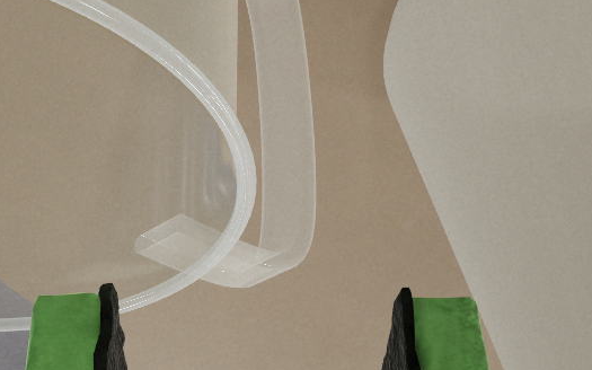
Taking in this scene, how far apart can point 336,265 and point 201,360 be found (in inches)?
4.16

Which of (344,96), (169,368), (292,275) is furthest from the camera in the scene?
(169,368)

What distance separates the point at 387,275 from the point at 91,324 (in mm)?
308

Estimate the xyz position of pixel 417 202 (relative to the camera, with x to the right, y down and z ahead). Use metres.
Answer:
(0.040, 0.006, 0.366)

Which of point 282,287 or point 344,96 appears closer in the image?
point 344,96

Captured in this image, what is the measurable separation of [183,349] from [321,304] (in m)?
0.073

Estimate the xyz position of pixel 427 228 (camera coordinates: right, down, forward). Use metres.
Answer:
(0.046, 0.015, 0.381)

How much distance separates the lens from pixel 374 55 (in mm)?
298

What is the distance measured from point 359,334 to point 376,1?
0.210 m

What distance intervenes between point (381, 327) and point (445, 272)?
0.054 metres

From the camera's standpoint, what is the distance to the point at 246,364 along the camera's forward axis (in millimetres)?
484

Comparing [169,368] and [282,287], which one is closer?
[282,287]

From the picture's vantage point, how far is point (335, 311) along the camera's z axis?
438mm

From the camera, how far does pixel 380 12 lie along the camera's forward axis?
282mm

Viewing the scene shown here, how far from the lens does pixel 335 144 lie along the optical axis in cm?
33.5

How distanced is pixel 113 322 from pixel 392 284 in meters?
0.314

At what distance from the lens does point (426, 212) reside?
372mm

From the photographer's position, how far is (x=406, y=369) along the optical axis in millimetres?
109

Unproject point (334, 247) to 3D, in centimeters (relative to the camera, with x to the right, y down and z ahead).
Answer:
(1.4, 2.2, 39.2)

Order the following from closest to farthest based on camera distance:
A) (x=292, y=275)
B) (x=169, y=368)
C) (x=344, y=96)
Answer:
(x=344, y=96) < (x=292, y=275) < (x=169, y=368)

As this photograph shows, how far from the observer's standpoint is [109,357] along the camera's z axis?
10.8cm

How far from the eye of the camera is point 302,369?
1.606 ft
